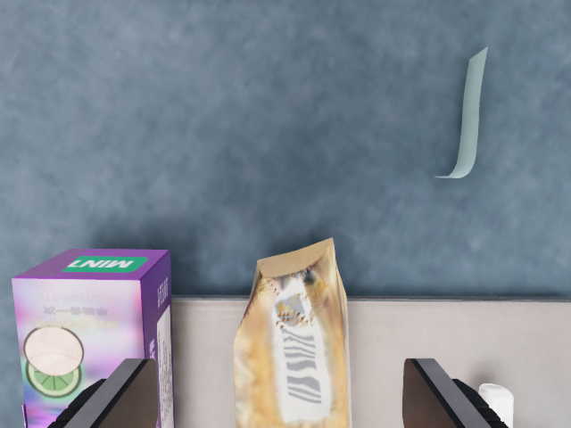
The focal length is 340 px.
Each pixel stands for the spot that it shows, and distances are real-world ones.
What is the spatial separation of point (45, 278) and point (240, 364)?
9.0 centimetres

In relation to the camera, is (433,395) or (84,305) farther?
(84,305)

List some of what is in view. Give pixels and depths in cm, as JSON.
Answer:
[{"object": "golden orange snack package", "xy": [312, 353], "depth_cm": 15.0}, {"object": "pale curved strip", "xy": [473, 89], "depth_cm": 17.6}]

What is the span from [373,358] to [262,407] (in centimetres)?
7.1

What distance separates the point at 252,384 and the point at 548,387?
167 mm

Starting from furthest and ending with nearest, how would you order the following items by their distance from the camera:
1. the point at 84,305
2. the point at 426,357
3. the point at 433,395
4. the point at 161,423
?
the point at 426,357 → the point at 161,423 → the point at 84,305 → the point at 433,395

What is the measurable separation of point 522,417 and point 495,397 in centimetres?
4.8

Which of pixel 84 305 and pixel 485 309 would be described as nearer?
pixel 84 305

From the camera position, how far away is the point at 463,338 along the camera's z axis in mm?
186

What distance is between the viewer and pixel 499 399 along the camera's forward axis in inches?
6.45

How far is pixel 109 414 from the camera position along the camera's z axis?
0.069m

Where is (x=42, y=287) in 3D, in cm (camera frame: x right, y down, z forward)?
(-10.3, 3.1, 14.3)

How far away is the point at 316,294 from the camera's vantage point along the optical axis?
158 mm

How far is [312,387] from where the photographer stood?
0.150 m

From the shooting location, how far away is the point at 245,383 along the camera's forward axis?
0.490 feet

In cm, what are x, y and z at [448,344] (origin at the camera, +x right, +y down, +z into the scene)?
(9.0, 7.2, 18.7)

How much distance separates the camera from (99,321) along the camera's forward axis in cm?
14.4

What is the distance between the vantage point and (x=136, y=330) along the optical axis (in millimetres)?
144
